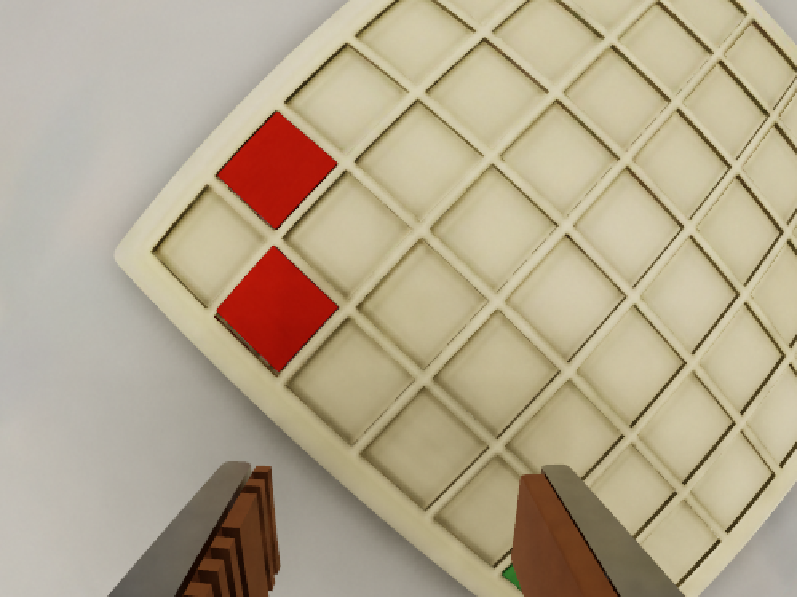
Input: Robot hand: nearer to the red square tile at (273, 192) or to pixel (356, 385)?
Output: Pixel (356, 385) is the closer one.
Input: Find the gripper displacement, left-right and up-down in the camera view, that aligns it with pixel (751, 114). (Unit: mm)
Output: 119 mm to the right and 86 mm up to line up with pixel (751, 114).
Input: Is pixel (452, 131) on the left or right of the gripper as seen in the photo?
Output: Pretty sure it's right.
Input: How far should the end effector advance along its axis to be level with pixel (751, 114) in mm?
Output: Looks like 87 mm.
Input: How far ahead of your fingertips is pixel (452, 131), counting only the way the gripper faces in mm?
Output: Pixel (452, 131) is 87 mm ahead.
